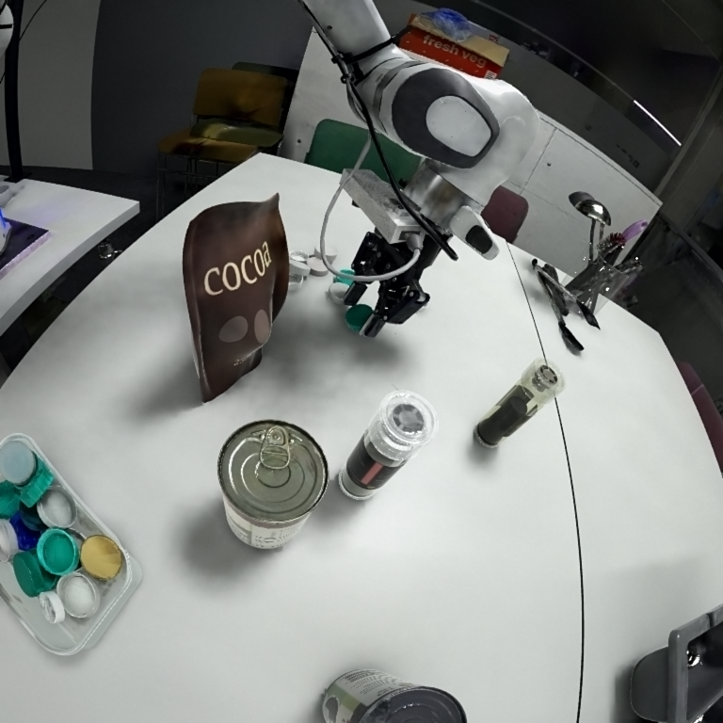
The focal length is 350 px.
Seen from the camera, the spot at [359, 326] lies at a depth of 47.5 cm.
The direct distance between the shaker seen at [509, 415] and the tin can seen at [283, 470] works out to 27.0 cm.
The range from the camera to the shaker seen at [509, 415] is 37.8 cm.
